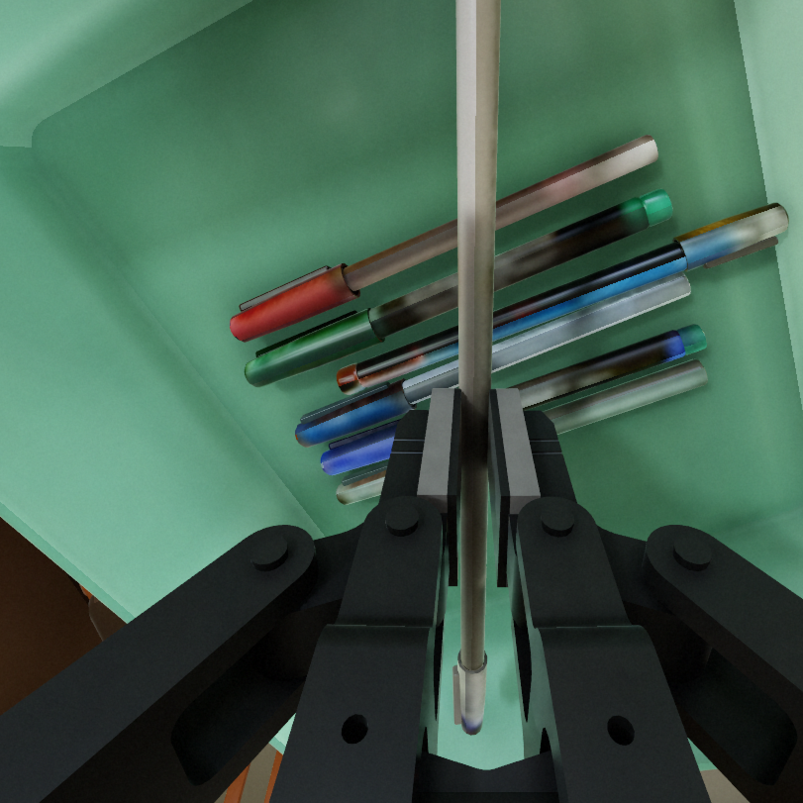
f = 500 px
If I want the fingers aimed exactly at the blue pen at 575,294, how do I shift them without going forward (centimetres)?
3.2cm right, 1.6cm up

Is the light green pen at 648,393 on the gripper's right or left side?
right

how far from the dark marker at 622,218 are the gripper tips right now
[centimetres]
around 7.8cm

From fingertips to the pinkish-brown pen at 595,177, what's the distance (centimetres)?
around 8.0cm

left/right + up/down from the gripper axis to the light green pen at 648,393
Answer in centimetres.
5.9cm right, 2.0cm down

